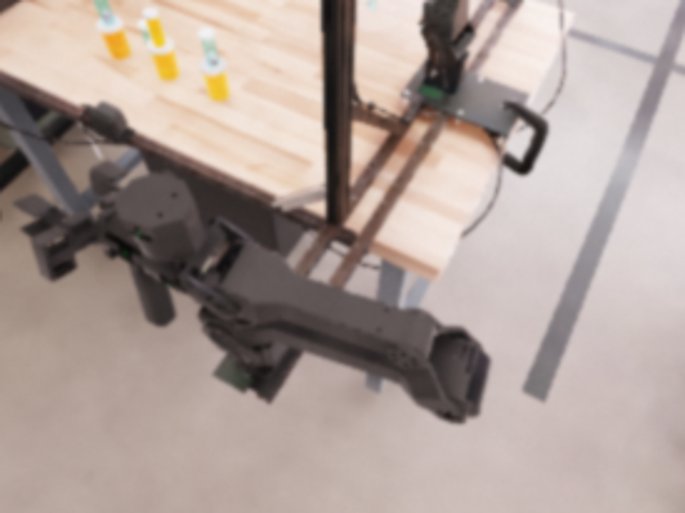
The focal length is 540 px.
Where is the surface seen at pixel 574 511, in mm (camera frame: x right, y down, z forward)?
(609, 667, 1378)

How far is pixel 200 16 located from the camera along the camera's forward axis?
3.772 ft

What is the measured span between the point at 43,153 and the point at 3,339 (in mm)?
584

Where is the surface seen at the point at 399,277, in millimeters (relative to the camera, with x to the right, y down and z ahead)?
(108, 39, 991)

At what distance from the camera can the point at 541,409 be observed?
5.000 ft

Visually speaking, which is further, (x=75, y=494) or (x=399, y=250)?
(x=75, y=494)

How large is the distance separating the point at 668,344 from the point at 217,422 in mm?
1377

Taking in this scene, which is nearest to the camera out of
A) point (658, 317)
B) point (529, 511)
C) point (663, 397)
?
point (529, 511)

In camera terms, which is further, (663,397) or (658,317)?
(658,317)

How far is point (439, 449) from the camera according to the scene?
1465 millimetres

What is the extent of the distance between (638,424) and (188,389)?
1.290 metres

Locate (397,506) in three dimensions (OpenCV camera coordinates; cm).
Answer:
(14.6, 64.8, 138.7)

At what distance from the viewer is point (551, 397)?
60.78 inches

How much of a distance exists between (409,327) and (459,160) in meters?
0.507

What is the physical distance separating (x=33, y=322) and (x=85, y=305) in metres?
0.151

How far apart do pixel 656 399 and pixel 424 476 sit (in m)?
0.730

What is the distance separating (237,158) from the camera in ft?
3.068

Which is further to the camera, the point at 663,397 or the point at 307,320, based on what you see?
the point at 663,397

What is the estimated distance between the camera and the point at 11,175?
1.823 m

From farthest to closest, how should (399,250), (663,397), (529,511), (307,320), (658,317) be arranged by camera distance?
(658,317)
(663,397)
(529,511)
(399,250)
(307,320)

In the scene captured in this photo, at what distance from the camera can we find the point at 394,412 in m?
1.520

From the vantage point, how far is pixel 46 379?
1.571m

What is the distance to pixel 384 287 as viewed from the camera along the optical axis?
3.436 feet
